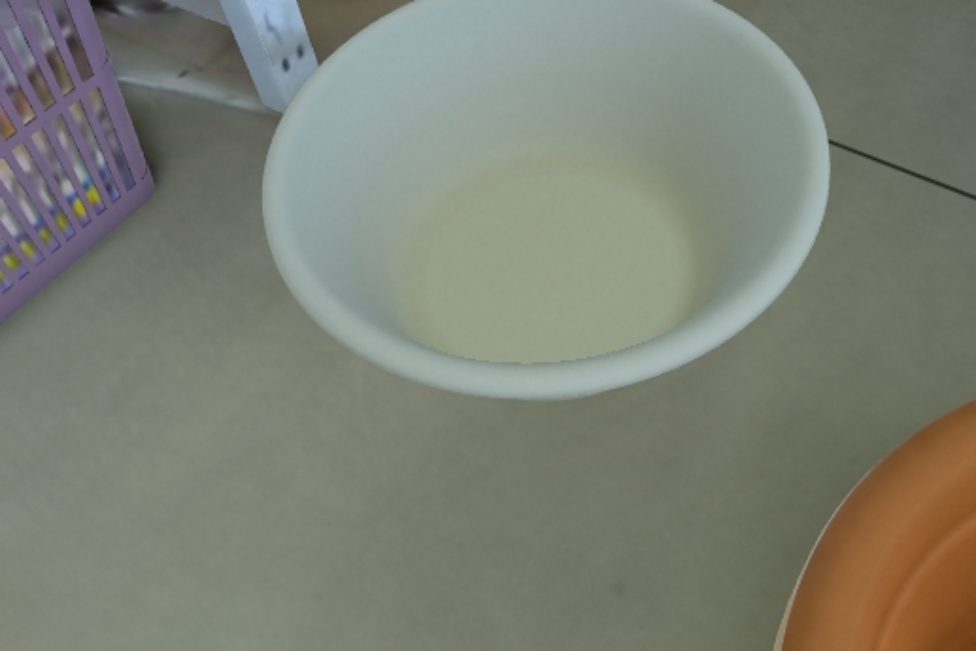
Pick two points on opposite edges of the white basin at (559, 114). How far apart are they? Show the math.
True size ≈ 28.5 cm
Edge pixels: (272, 252), (821, 115)
Size in the image = √((821 - 272)² + (252 - 115)²) = 566 px
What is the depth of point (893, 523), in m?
0.330
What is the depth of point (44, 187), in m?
0.588
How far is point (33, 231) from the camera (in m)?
0.590
